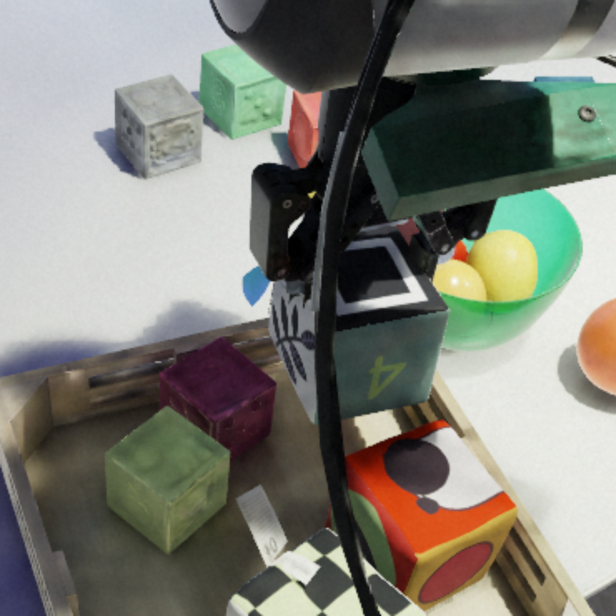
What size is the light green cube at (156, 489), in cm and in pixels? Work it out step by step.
Actual size: about 7.5 cm
Endpoints: (130, 523), (203, 431)
Apparent size = sqrt((203 - 130)^2 + (523 - 431)^2) = 117 px
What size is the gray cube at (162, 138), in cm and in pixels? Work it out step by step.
Actual size: about 7.5 cm
Endpoints: (147, 80), (171, 171)
Apparent size = sqrt((171 - 147)^2 + (171 - 80)^2) = 94 px
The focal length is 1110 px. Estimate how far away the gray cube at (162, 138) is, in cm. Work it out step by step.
Distance from the camera = focal length * actual size / apparent size = 1110 * 7.5 / 94 = 88.6 cm
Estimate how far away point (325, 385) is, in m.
0.308
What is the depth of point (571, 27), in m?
0.386
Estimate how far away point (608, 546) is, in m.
0.724
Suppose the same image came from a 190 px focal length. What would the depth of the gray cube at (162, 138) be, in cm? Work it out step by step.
Distance from the camera = focal length * actual size / apparent size = 190 * 7.5 / 94 = 15.2 cm
